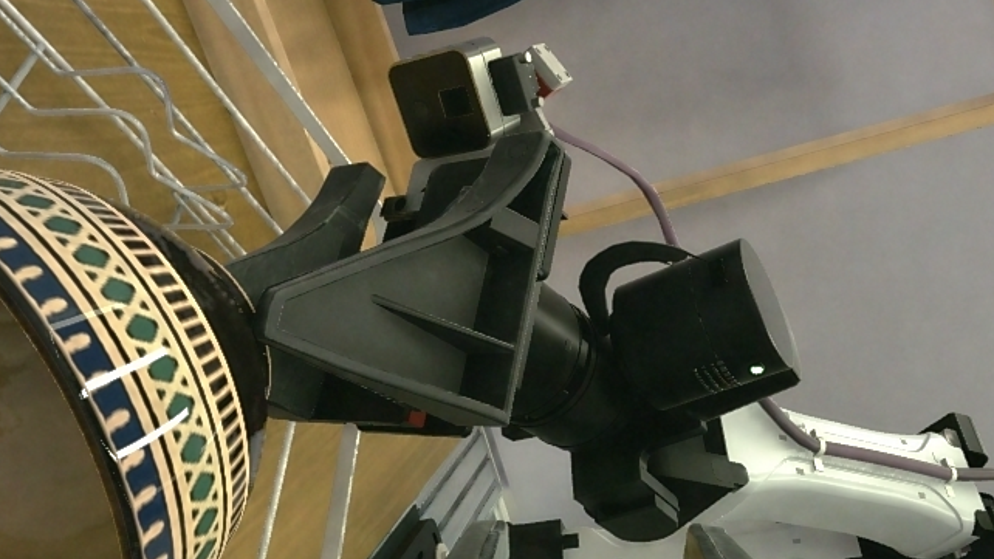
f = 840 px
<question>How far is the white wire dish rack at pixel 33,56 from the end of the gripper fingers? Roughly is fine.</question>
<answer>about 42 cm</answer>
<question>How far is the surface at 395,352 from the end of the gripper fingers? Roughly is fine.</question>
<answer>about 13 cm</answer>
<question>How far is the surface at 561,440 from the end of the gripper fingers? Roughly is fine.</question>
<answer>about 25 cm</answer>
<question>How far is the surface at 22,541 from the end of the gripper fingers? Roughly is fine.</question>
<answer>about 17 cm</answer>
